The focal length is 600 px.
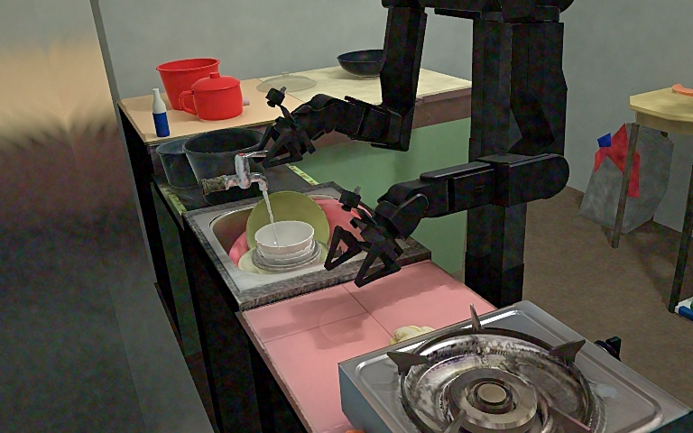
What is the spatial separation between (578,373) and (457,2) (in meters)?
0.835

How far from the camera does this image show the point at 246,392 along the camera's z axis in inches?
72.45

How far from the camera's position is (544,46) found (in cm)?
112.8

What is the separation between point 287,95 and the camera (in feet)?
7.779

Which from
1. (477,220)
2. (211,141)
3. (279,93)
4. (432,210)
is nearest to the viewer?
(432,210)

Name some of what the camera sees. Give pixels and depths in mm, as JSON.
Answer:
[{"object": "black pan", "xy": [353, 62], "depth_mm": 2491}, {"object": "red lidded container", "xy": [218, 95], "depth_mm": 2037}, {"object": "bowl", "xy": [315, 254], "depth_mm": 1345}, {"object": "glass lid", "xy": [292, 82], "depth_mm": 2452}, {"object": "stainless steel sink", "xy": [213, 228], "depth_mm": 1471}, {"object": "silver tap", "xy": [248, 178], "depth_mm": 1211}]

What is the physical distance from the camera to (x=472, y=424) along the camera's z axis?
28.27 inches

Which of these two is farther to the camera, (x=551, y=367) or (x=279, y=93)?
(x=279, y=93)

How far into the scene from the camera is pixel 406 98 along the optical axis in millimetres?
1500

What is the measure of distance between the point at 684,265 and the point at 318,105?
1748 millimetres

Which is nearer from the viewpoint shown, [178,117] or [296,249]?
[296,249]

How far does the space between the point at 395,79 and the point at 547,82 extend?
0.432 meters

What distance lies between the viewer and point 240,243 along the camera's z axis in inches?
57.96

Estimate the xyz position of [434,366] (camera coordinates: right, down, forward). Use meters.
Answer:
(0.119, 0.203, 0.817)

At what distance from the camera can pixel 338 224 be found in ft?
5.038

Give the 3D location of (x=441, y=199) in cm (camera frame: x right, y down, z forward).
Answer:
(17.1, -3.0, 108.7)

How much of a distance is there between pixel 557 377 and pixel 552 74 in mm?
616

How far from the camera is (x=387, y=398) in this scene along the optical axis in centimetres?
74.6
